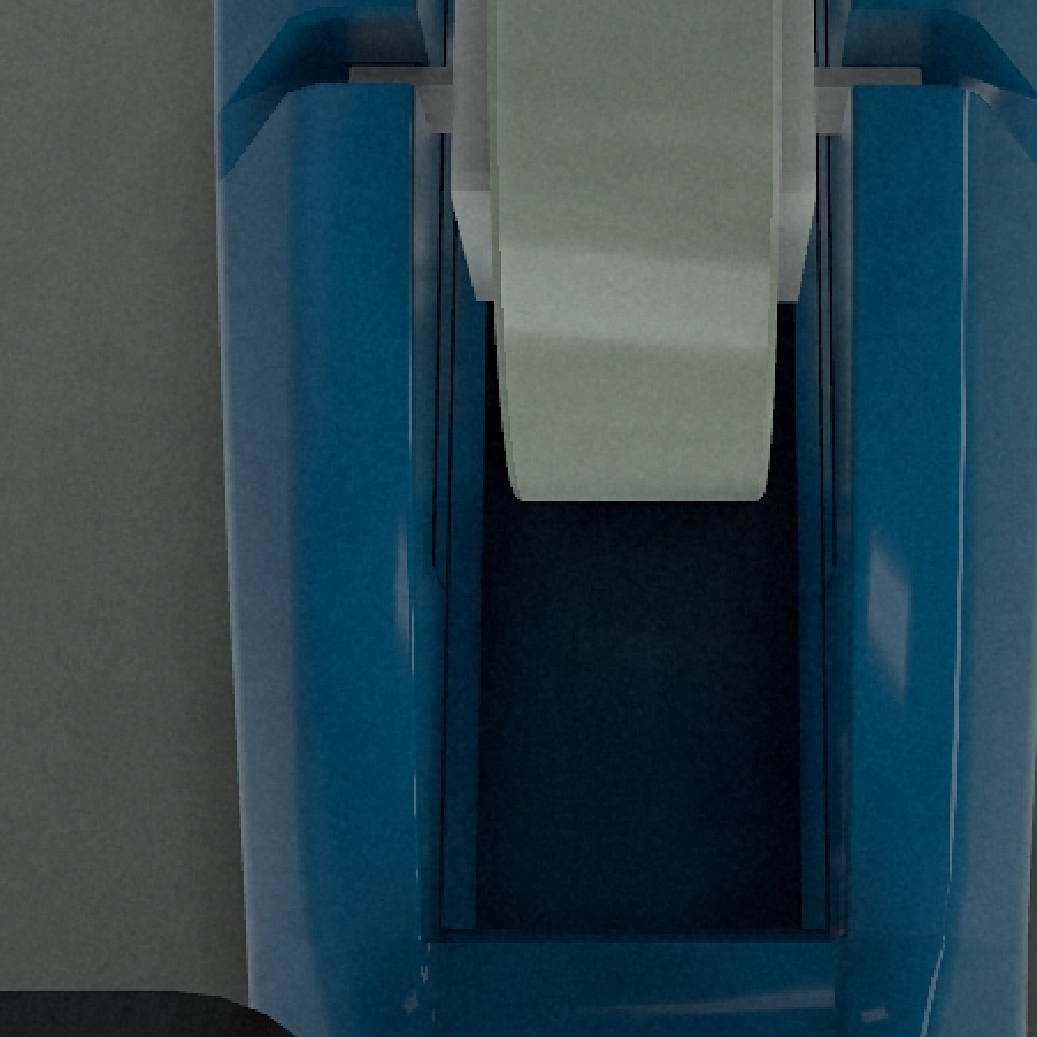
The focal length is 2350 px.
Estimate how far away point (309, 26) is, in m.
0.128
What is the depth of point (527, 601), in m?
0.160
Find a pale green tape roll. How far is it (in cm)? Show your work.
Location: (651, 58)
Edge pixels: (490, 188), (779, 188)
Size in pixels = 779 − 490 = 289 px
Actual size ≈ 1.4 cm
Distance = focal length × actual size / size in pixels = 2350 × 1.4 / 289 = 11.4 cm
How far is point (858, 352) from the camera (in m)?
0.125
